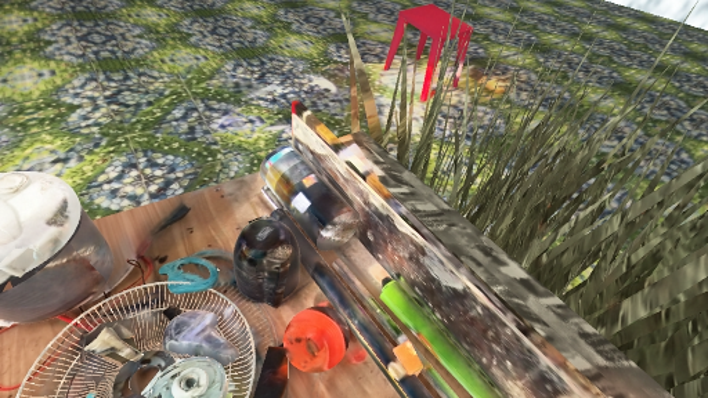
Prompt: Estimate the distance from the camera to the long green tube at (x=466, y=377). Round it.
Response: 61 cm

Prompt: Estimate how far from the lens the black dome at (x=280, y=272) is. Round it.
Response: 64 cm

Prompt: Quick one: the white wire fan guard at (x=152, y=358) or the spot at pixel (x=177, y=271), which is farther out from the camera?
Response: the spot at pixel (x=177, y=271)

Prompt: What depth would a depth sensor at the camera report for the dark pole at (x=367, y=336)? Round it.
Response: 64 cm

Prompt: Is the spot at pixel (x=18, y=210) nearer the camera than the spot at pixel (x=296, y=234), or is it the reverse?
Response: the spot at pixel (x=18, y=210)

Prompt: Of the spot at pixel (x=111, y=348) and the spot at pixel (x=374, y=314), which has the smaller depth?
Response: the spot at pixel (x=111, y=348)

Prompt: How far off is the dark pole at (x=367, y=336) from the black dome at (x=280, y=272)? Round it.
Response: 19 cm

